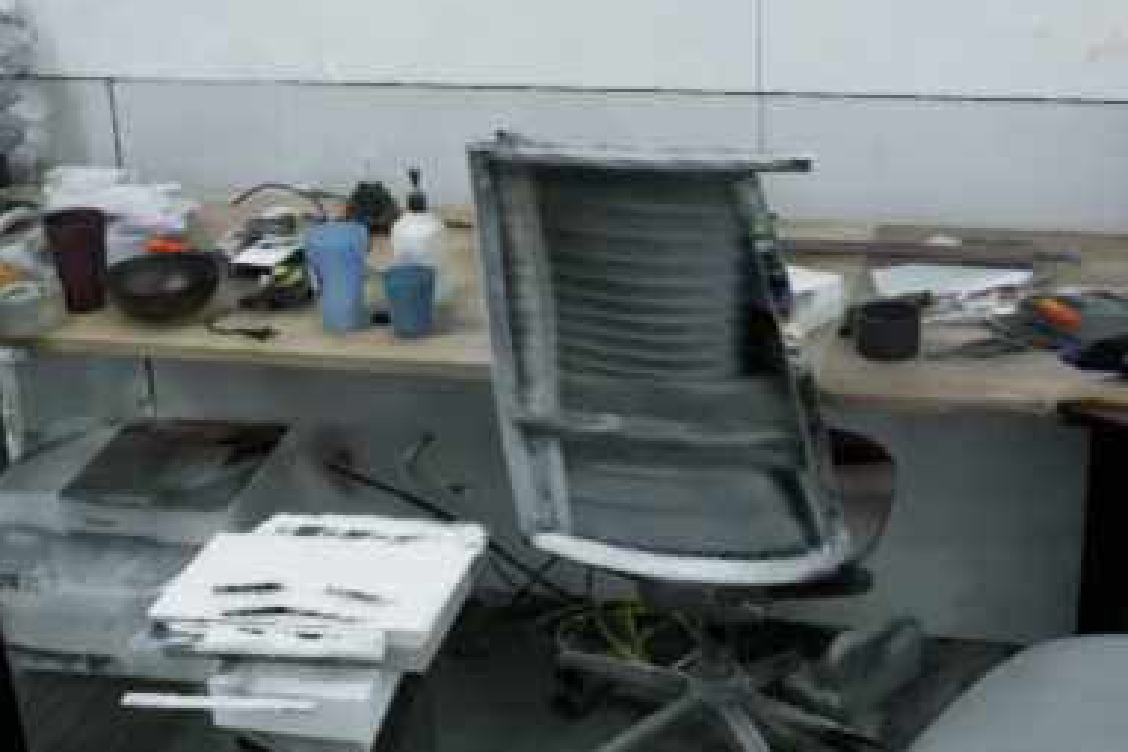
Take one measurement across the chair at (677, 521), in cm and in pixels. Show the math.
Real span ≈ 48.7 cm
Endpoints: (518, 533), (891, 506)
Span in pixels = √((891 − 518)² + (533 − 506)²) = 374 px
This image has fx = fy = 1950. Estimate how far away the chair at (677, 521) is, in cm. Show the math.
Depth = focal length × real span ÷ span in pixels = 1950 × 48.7 ÷ 374 = 253.9 cm
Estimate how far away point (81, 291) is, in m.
2.756
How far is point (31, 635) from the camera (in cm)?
323.2
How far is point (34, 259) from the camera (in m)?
2.892
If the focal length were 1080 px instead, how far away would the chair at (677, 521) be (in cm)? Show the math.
Depth = focal length × real span ÷ span in pixels = 1080 × 48.7 ÷ 374 = 140.6 cm
